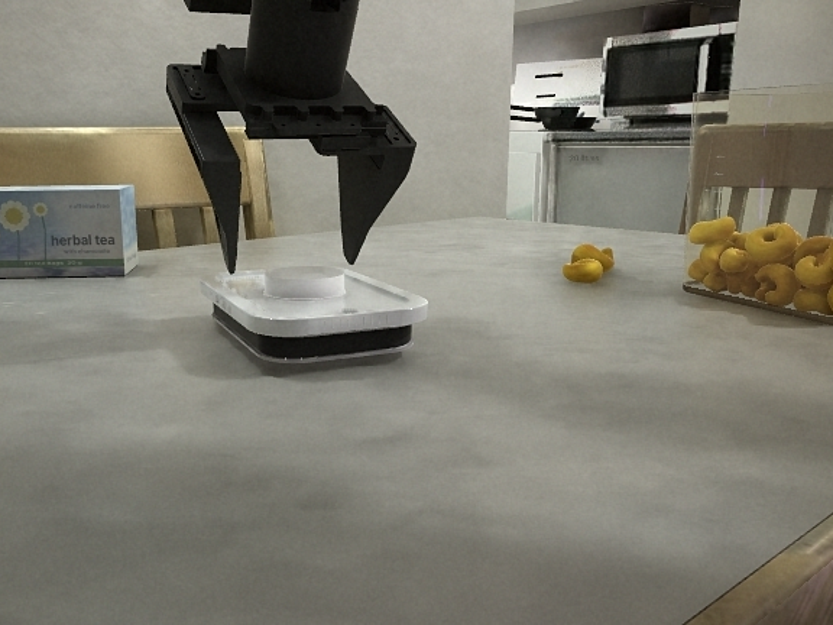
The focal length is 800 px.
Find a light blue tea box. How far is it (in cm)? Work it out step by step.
Pixel: (49, 220)
Endpoints: (55, 185), (57, 277)
Apparent size = sqrt((57 - 55)^2 + (277 - 185)^2) = 92 px
Real size: about 8.4 cm
Depth = focal length * real size / apparent size = 800 * 8.4 / 92 = 73.0 cm
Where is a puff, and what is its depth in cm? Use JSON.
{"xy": [583, 269], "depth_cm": 66.6}
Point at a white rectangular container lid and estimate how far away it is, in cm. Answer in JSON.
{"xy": [359, 311], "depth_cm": 42.4}
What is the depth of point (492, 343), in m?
0.481
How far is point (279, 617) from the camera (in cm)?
20.8
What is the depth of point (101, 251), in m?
0.722
